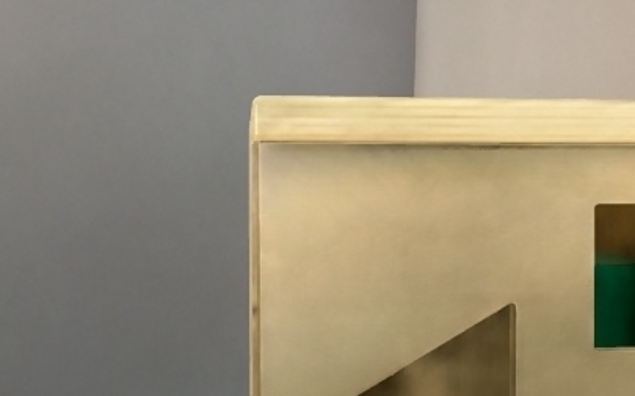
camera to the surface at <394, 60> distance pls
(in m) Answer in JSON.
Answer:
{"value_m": 0.633}
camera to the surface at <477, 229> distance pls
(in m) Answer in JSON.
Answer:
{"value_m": 0.179}
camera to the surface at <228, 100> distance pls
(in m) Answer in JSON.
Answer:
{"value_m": 0.626}
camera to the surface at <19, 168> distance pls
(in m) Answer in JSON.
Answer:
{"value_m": 0.619}
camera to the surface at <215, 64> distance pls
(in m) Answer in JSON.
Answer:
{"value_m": 0.620}
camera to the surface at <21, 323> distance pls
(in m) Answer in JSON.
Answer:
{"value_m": 0.641}
